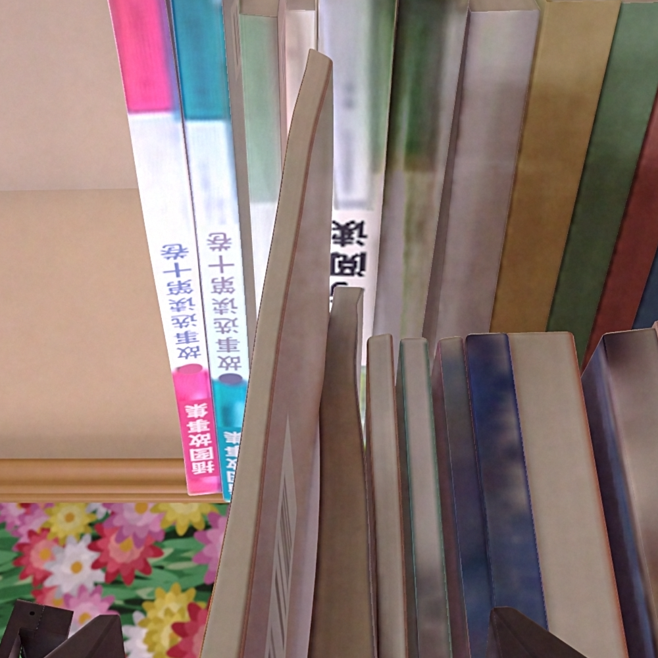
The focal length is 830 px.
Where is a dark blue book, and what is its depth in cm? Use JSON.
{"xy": [528, 590], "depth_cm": 17.3}
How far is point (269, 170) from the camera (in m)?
0.288
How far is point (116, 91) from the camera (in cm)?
108.4
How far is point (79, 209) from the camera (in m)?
1.213
